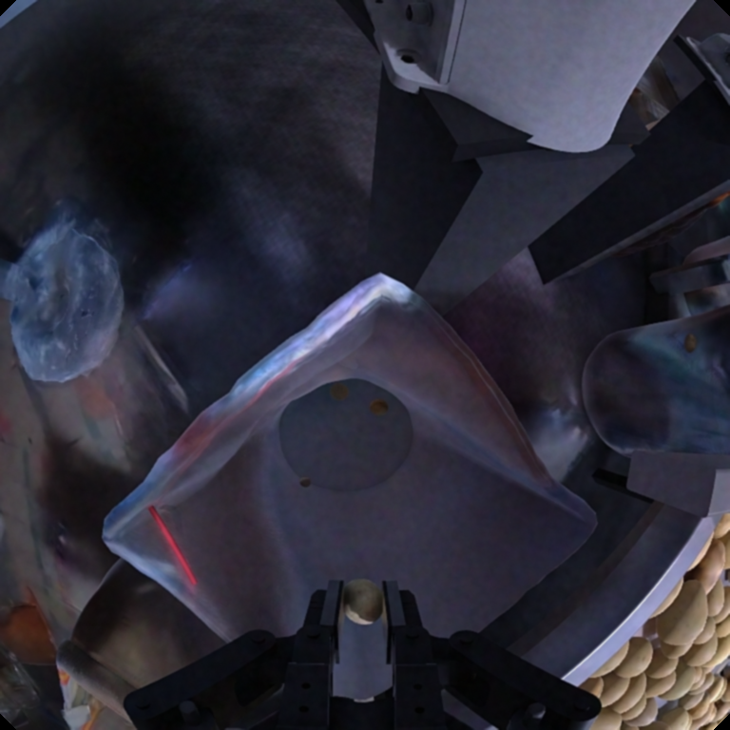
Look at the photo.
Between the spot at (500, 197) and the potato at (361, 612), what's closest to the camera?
the potato at (361, 612)
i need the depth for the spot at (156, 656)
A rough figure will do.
about 29cm
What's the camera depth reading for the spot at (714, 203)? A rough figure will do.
about 45cm
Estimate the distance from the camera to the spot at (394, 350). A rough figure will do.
about 26cm
